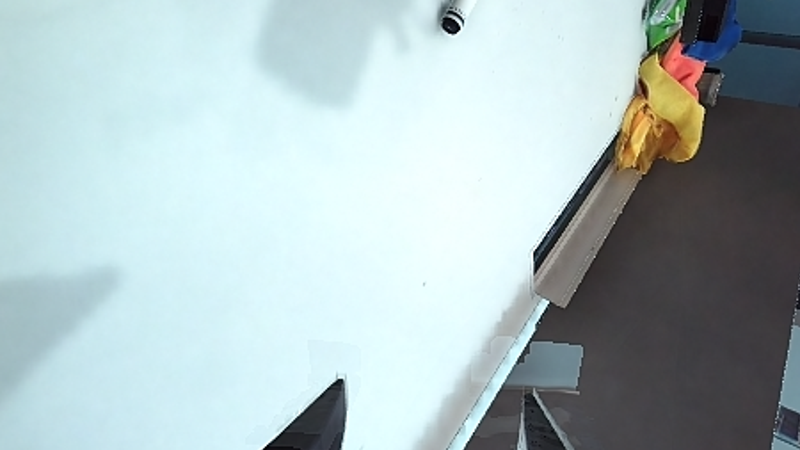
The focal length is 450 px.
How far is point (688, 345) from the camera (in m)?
0.650
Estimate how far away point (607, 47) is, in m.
0.646
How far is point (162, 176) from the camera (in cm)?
20.0
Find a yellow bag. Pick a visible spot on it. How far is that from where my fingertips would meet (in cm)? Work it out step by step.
Where the fingertips would meet: pixel (433, 380), depth ~ 10.1 cm
Yellow bag: pixel (649, 137), depth ~ 87.6 cm
Forward = object depth - fingertip depth = 87.6 - 10.1 = 77.5 cm
Right of the fingertips ~ 35.9 cm
Down from the fingertips ~ -16.7 cm
Straight-line distance = sqrt(forward**2 + right**2 + down**2) = sqrt(77.5**2 + 35.9**2 + (-16.7)**2) = 87.0 cm
